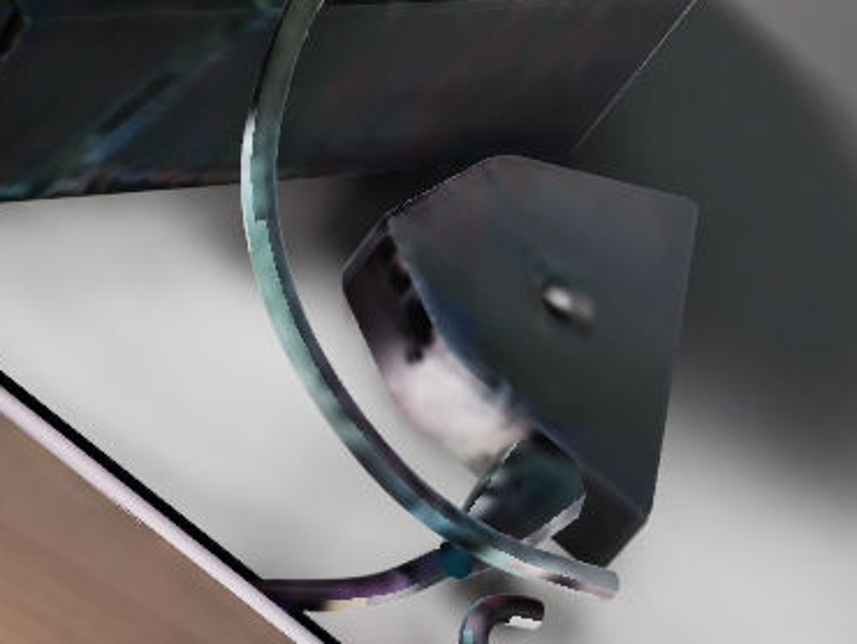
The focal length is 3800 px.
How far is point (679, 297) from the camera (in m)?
0.80
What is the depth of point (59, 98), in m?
0.72
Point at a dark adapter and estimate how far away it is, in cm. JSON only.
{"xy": [517, 304], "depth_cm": 77.3}
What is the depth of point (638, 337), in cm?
78.7
